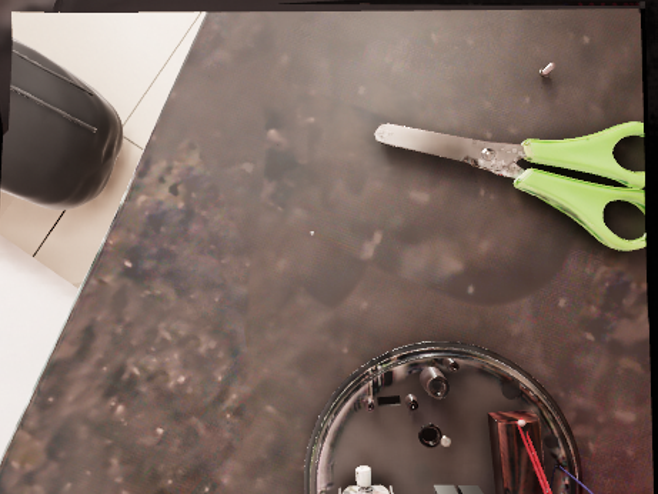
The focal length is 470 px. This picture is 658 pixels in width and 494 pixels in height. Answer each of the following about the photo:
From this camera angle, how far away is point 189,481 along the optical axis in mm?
210

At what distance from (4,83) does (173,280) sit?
0.668 feet

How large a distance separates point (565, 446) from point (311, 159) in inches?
6.48

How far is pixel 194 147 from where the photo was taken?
0.706 feet

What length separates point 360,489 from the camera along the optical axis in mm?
194

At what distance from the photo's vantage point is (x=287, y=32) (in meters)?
0.216

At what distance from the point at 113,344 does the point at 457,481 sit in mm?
163

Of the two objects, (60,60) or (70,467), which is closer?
(70,467)

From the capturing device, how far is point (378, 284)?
0.690 feet

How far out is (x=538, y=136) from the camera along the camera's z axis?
8.27 inches

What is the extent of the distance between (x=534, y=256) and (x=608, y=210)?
3.9cm

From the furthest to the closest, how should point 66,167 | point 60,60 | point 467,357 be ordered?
point 60,60 → point 66,167 → point 467,357

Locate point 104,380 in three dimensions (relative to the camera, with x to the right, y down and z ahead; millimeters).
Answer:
(-101, 60, 213)

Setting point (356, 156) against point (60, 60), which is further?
point (60, 60)

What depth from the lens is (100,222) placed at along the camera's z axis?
95.0cm

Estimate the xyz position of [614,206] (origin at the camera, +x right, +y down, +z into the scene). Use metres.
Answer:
(0.127, -0.018, 0.208)

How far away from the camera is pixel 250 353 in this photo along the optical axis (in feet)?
0.693
